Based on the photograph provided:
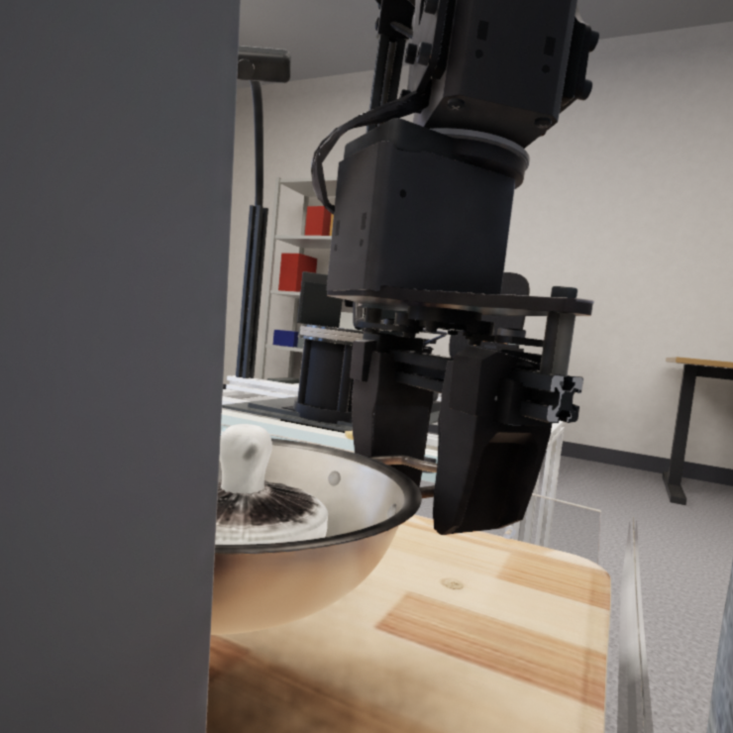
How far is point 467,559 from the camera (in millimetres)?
225

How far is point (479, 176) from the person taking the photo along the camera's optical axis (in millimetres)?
148

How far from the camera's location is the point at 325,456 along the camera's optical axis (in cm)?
17.6

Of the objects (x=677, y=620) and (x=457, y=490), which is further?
(x=677, y=620)

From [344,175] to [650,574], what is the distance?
1.990 meters

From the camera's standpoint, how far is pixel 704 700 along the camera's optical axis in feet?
3.631

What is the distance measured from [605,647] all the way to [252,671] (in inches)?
4.31

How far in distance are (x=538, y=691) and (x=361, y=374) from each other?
0.345 ft

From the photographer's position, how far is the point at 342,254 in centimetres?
15.1

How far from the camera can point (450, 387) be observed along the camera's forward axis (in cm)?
13.9

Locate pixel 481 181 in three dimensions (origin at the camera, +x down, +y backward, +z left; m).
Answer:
(-0.051, -0.149, -0.032)

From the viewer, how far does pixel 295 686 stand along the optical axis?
0.135m

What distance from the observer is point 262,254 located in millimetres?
795

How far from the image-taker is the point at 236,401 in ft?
1.833

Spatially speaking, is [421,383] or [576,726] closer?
[576,726]

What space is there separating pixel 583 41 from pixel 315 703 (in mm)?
176

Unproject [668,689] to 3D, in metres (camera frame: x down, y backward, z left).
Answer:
(0.691, -1.132, -0.644)

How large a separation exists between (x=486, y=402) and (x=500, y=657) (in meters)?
0.082

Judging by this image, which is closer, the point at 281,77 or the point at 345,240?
the point at 345,240

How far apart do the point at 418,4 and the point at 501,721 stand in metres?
0.196

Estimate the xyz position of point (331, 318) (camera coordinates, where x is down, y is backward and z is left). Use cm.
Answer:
(-4.4, -48.9, 3.2)

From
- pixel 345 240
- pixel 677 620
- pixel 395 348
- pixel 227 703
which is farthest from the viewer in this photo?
pixel 677 620

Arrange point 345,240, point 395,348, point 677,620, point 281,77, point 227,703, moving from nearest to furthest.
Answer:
point 227,703 < point 345,240 < point 395,348 < point 281,77 < point 677,620
